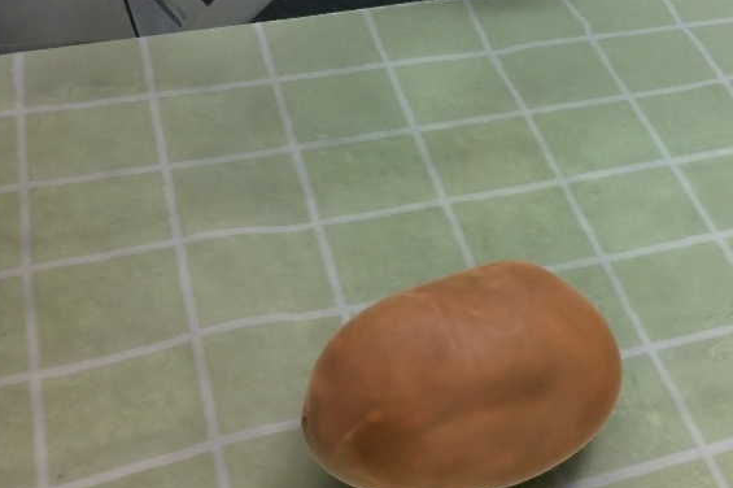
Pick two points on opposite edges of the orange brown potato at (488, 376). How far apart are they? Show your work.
Real span ≈ 9.1 cm
Edge pixels: (303, 437), (614, 336)
Span in pixels = √((614 − 303)² + (437 − 336)²) = 327 px
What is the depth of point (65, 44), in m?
0.637
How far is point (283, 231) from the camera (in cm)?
36.5
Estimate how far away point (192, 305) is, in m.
0.334
